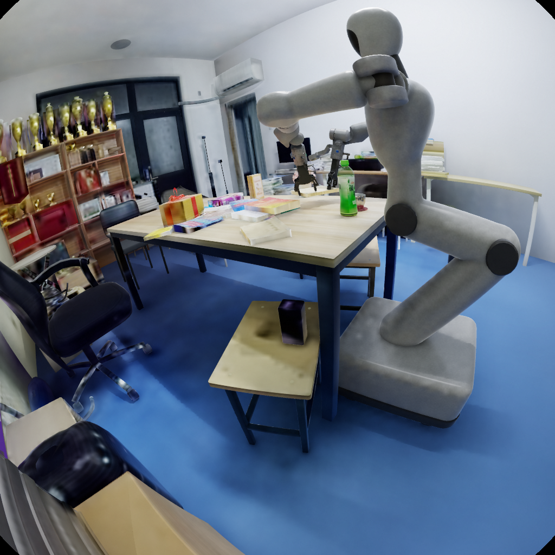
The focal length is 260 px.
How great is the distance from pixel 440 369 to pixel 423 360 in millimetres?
77

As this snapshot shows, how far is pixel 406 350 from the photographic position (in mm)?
866

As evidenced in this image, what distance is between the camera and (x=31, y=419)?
54.2cm

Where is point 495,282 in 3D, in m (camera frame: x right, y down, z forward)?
(0.680, 0.014, 0.616)

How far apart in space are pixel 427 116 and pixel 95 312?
4.949 feet

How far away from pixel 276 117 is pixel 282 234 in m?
0.34

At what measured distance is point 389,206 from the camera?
75.1 centimetres

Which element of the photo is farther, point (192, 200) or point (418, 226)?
point (192, 200)

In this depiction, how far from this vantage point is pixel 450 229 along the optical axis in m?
0.64

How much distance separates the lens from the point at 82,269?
1.25 m

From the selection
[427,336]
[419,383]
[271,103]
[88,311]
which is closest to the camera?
[271,103]

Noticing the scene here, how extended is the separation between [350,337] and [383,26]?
1.09 meters

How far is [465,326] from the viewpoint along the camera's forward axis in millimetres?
902

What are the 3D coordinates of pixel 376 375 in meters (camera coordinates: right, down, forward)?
(0.349, 0.347, 0.831)

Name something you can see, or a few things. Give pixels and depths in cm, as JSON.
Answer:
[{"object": "tan upright block", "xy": [256, 191], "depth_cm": 148.0}, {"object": "office chair", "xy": [110, 311], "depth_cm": 105.1}, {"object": "stool", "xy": [276, 367], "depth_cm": 70.5}, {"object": "small black box", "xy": [289, 332], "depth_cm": 75.8}, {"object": "cream book", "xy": [268, 232], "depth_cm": 80.3}, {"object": "blue paperback book", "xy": [187, 228], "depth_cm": 100.2}]

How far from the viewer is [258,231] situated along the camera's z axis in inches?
32.45

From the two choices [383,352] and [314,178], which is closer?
[383,352]

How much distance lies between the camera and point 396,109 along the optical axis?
52.6 cm
